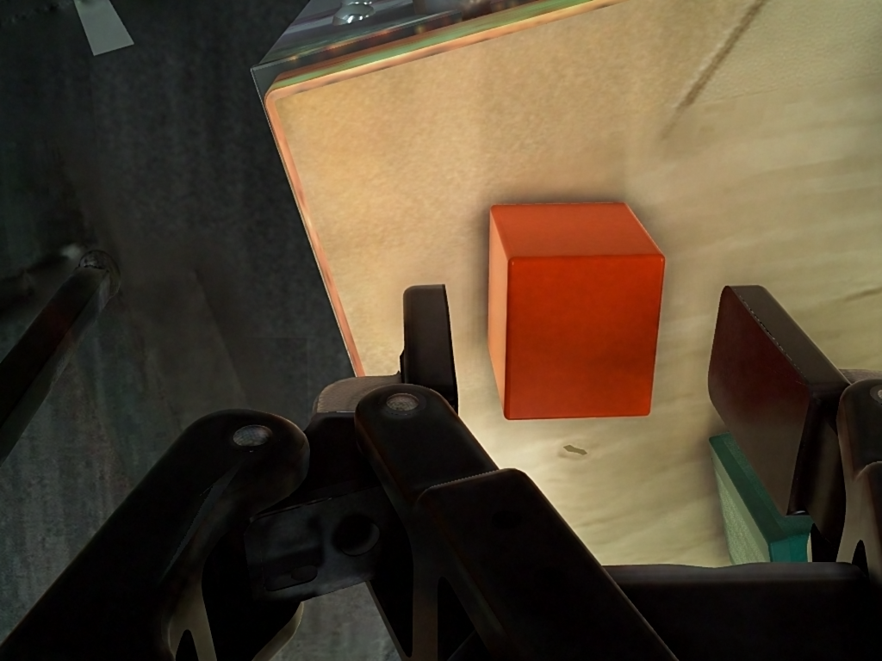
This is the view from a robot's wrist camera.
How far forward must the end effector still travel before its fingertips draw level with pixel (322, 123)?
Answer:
Roughly 0.036 metres
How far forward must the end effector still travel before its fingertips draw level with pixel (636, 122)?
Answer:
Roughly 0.035 metres
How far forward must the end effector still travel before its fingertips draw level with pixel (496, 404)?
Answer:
Roughly 0.034 metres
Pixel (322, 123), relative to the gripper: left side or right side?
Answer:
Left
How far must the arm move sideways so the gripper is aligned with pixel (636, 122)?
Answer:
0.016 metres to the right
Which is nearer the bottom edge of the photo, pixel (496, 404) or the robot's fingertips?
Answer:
Pixel (496, 404)
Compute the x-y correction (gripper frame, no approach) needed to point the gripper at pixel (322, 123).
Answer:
0.045 metres to the left, then 0.028 metres up
